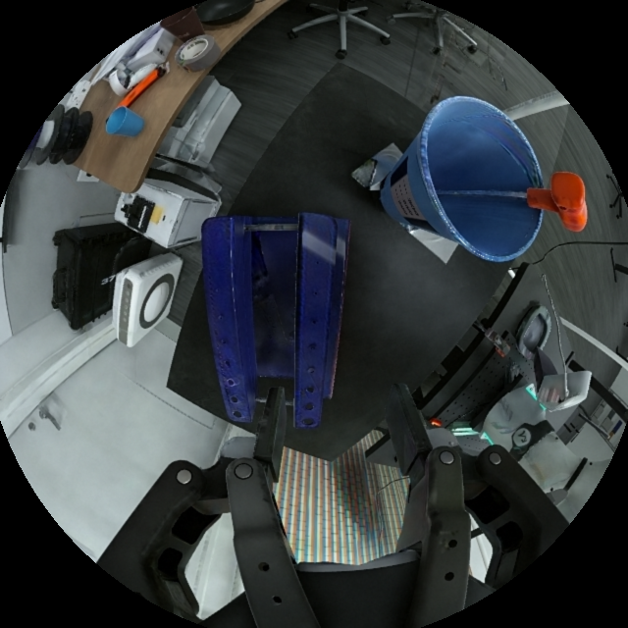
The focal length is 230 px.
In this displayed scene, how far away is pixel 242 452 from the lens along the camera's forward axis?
0.211 feet

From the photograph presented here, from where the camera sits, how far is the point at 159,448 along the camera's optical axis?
2.474 ft

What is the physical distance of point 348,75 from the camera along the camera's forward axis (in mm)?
144

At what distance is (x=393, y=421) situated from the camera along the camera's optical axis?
0.088 m

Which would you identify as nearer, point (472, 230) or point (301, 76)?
point (472, 230)

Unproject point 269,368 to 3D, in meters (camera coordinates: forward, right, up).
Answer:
(0.275, -0.055, -0.068)

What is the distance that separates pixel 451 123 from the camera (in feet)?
0.278

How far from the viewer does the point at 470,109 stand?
0.066 meters

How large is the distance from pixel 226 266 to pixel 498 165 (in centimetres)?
20.4

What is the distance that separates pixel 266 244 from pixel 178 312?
1.371 m

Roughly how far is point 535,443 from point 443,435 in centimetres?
45.5

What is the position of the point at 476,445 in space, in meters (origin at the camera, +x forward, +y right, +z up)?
(0.483, 0.489, -0.397)

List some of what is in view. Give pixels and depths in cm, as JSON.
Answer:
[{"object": "small blue cup", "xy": [135, 129], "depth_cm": 30.5}, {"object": "air purifier", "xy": [133, 305], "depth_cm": 81.1}, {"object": "blue tool holder", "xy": [291, 260], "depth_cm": 22.4}, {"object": "orange handled screwdriver", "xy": [533, 194], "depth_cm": 7.1}]

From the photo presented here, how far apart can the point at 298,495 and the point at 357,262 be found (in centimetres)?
105.4

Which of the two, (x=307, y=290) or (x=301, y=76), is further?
(x=301, y=76)

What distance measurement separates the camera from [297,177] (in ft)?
0.636

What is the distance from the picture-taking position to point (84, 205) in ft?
2.057

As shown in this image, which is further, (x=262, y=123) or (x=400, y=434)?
(x=262, y=123)
